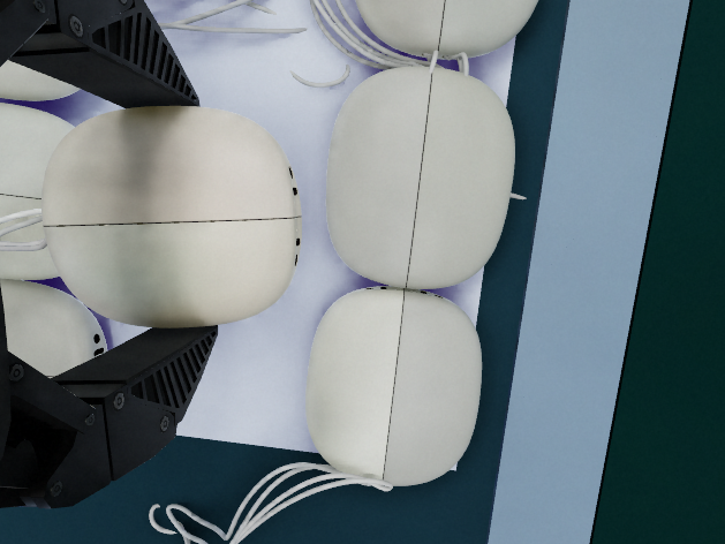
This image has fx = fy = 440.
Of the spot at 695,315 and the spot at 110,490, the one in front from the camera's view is the spot at 695,315.
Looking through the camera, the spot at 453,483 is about 248 millimetres away.
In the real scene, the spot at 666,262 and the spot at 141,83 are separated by 244 millimetres, point to point.
